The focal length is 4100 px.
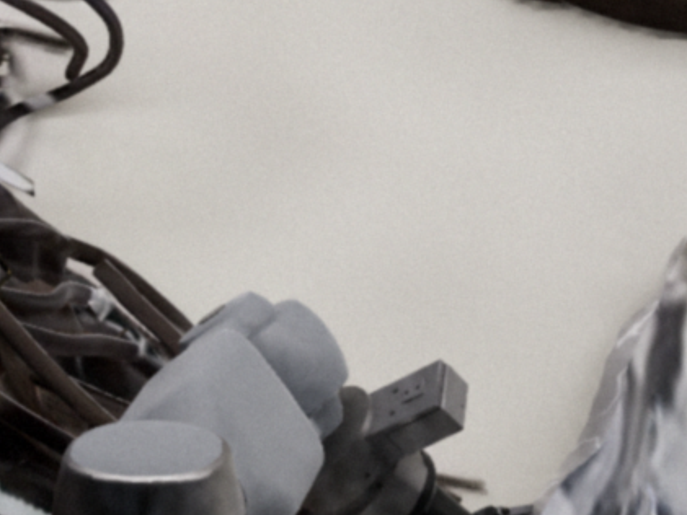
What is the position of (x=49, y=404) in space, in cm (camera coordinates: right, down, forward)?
(-18.2, 9.2, 254.0)

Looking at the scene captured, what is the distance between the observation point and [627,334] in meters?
2.706

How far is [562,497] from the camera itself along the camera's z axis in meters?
2.527

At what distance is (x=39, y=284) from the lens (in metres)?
2.616

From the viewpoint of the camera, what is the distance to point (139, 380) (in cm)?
262.2

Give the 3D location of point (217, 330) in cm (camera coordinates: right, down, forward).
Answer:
(-7.2, 4.2, 235.5)

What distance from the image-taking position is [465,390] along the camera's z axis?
2401 mm

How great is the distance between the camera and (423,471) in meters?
2.424

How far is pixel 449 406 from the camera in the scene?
93.57 inches

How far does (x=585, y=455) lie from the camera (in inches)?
101.03

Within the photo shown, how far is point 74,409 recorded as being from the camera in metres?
2.483
